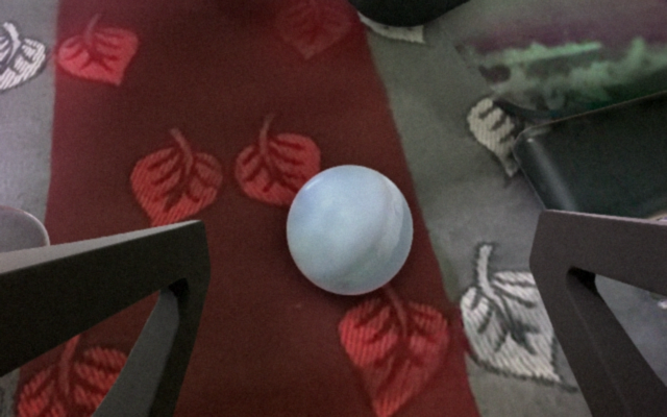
From the camera's viewpoint, the closer of the bluish white ball near (348, 235) and point (462, 287) is the bluish white ball near (348, 235).
From the camera's viewpoint, the closer of point (342, 266) and point (421, 294) is point (342, 266).
From the camera's viewpoint, the closer of point (467, 17) and point (525, 247) is point (525, 247).
From the camera's viewpoint, the closer of point (60, 346) and point (104, 157) is point (60, 346).
The real-world distance between point (467, 17) and point (342, 266) is approximately 19.6 cm.
